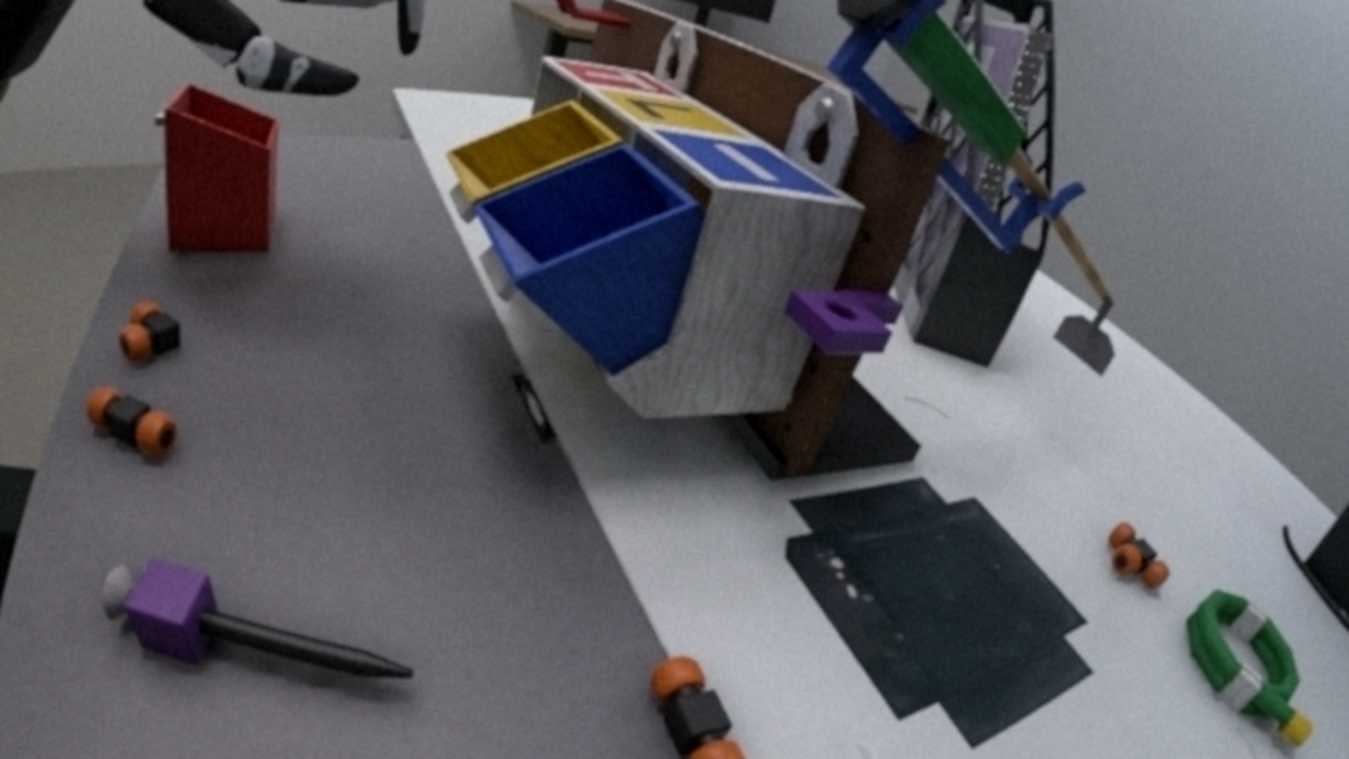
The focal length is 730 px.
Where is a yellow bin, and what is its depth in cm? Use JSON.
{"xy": [522, 162], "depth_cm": 38.0}
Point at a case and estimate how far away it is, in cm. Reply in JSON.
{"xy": [756, 351], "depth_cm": 31.3}
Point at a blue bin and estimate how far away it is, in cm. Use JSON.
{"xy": [615, 225], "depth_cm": 33.6}
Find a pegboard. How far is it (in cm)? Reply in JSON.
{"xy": [856, 316], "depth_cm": 26.7}
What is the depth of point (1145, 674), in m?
0.28
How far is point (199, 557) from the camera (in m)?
0.23
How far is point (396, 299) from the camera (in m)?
0.42
